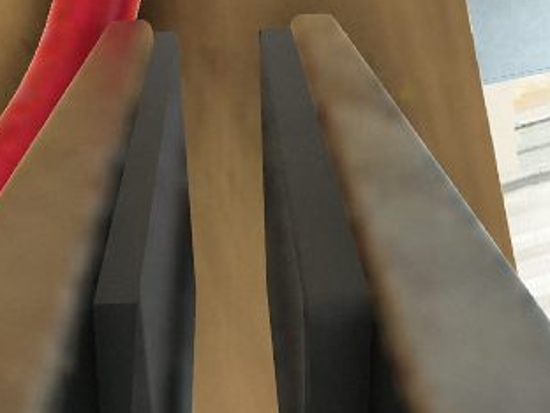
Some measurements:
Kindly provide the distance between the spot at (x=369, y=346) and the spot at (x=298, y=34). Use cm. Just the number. 4.6
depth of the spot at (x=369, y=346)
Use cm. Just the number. 4.2
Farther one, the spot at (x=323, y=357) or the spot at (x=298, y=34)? spot at (x=298, y=34)
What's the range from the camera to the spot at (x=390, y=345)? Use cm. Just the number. 3.7
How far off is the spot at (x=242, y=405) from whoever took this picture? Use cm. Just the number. 13.0
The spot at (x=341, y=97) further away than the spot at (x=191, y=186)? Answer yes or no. No
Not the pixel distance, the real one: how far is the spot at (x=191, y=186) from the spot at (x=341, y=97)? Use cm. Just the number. 5.3
